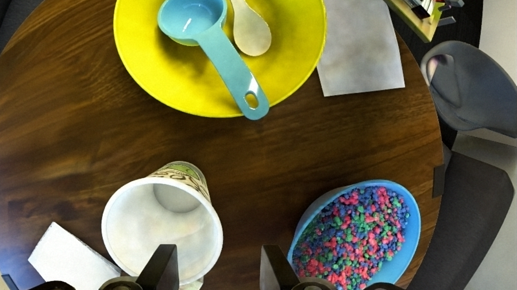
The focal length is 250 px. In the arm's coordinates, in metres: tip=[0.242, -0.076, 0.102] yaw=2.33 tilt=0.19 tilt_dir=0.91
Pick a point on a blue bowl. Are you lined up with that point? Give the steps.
Blue bowl: at (410, 244)
Going straight down, the gripper lands at: (216, 165)
Gap right in the picture ≈ 0.235 m
Gap up in the picture ≈ -0.084 m
Picture right, in the arm's axes = (cos(yaw), sin(yaw)) = (cos(2.33), sin(2.33)) = (-0.688, 0.725)
Picture up, in the arm's axes = (-sin(yaw), cos(yaw)) = (-0.725, -0.688)
Move = gap right · picture right + gap up · picture up = 0.235 · (-0.688, 0.725) + (-0.084) · (-0.725, -0.688) = (-0.101, 0.228) m
Goal = tip + move = (0.242, -0.076) + (-0.101, 0.228) = (0.141, 0.152) m
Length of the move = √((-0.101)² + 0.228²) = 0.249 m
Lined up (within 0.02 m)? 0.249 ≥ 0.02, so no
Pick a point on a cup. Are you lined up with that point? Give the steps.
Cup: at (182, 211)
Going straight down, the gripper lands at: (216, 165)
Gap right in the picture ≈ -0.039 m
Gap up in the picture ≈ -0.051 m
Picture right, in the arm's axes = (cos(yaw), sin(yaw)) = (cos(2.33), sin(2.33)) = (-0.688, 0.725)
Picture up, in the arm's axes = (-sin(yaw), cos(yaw)) = (-0.725, -0.688)
Move = gap right · picture right + gap up · picture up = -0.039 · (-0.688, 0.725) + (-0.051) · (-0.725, -0.688) = (0.064, 0.007) m
Goal = tip + move = (0.242, -0.076) + (0.064, 0.007) = (0.306, -0.069) m
Length of the move = √(0.064² + 0.007²) = 0.064 m
Lined up (within 0.02 m)? 0.064 ≥ 0.02, so no
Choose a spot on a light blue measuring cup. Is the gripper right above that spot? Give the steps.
Light blue measuring cup: at (193, 25)
Going straight down, the gripper lands at: (216, 165)
Gap right in the picture ≈ -0.022 m
Gap up in the picture ≈ 0.147 m
Picture right, in the arm's axes = (cos(yaw), sin(yaw)) = (cos(2.33), sin(2.33)) = (-0.688, 0.725)
Picture up, in the arm's axes = (-sin(yaw), cos(yaw)) = (-0.725, -0.688)
Move = gap right · picture right + gap up · picture up = -0.022 · (-0.688, 0.725) + 0.147 · (-0.725, -0.688) = (-0.091, -0.117) m
Goal = tip + move = (0.242, -0.076) + (-0.091, -0.117) = (0.151, -0.193) m
Length of the move = √((-0.091)² + (-0.117)²) = 0.148 m
Lined up (within 0.02 m)? 0.148 ≥ 0.02, so no
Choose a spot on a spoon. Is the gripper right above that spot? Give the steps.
Spoon: at (254, 26)
Going straight down, the gripper lands at: (216, 165)
Gap right in the picture ≈ 0.037 m
Gap up in the picture ≈ 0.145 m
Picture right, in the arm's axes = (cos(yaw), sin(yaw)) = (cos(2.33), sin(2.33)) = (-0.688, 0.725)
Picture up, in the arm's axes = (-sin(yaw), cos(yaw)) = (-0.725, -0.688)
Move = gap right · picture right + gap up · picture up = 0.037 · (-0.688, 0.725) + 0.145 · (-0.725, -0.688) = (-0.131, -0.073) m
Goal = tip + move = (0.242, -0.076) + (-0.131, -0.073) = (0.111, -0.149) m
Length of the move = √((-0.131)² + (-0.073)²) = 0.150 m
Lined up (within 0.02 m)? 0.150 ≥ 0.02, so no
